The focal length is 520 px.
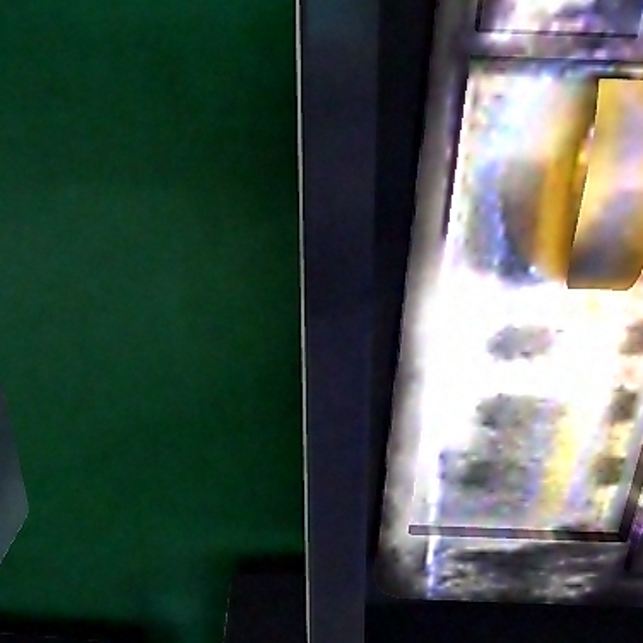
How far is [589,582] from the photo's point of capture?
129mm

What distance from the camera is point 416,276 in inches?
3.80

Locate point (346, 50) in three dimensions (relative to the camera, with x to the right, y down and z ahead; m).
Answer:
(0.004, -0.039, 0.070)

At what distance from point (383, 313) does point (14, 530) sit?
71mm

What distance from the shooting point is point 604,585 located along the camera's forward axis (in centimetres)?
12.9

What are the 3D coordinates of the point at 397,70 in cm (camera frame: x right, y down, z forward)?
(1.3, -4.5, 8.7)

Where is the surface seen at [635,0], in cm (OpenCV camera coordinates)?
(4.9, -5.1, 8.0)

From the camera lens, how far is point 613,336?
0.350 feet

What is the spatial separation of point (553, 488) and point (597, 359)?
0.101ft

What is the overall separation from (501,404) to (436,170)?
0.051m

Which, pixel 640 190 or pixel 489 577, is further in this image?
pixel 489 577

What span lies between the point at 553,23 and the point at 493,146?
0.067ft

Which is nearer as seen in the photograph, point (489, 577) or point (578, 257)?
point (578, 257)

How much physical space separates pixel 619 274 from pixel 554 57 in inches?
1.58

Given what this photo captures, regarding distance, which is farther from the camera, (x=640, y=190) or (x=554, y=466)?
(x=554, y=466)

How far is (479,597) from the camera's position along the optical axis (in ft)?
0.422

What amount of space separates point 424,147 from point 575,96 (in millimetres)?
27

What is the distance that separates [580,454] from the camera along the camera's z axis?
0.385ft

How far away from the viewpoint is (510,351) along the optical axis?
107 millimetres

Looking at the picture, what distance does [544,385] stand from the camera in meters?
0.110

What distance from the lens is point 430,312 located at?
0.100 meters
